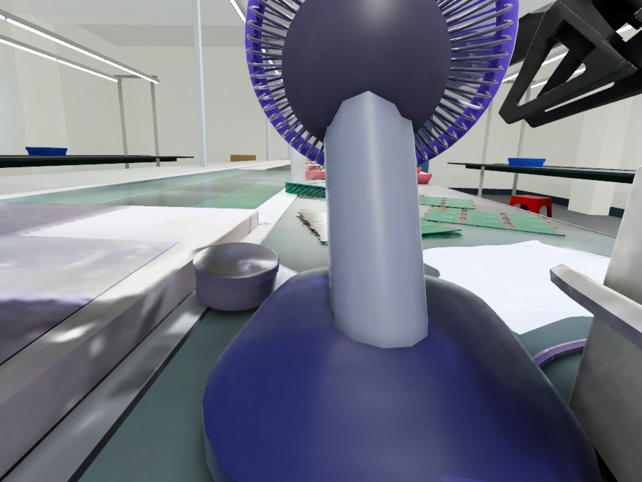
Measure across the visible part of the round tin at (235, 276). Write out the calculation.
Physical size ≈ 4.0 cm
Endpoints: (195, 276), (276, 276)
Apparent size = 276 - 195 = 81 px
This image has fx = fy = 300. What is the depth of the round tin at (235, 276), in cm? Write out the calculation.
Depth = focal length * physical size / apparent size = 300 * 4.0 / 81 = 14.8 cm
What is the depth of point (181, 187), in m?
0.712
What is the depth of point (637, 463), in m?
0.066
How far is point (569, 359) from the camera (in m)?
0.121
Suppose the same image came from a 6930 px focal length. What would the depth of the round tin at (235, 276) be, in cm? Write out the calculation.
Depth = focal length * physical size / apparent size = 6930 * 4.0 / 81 = 342.2 cm
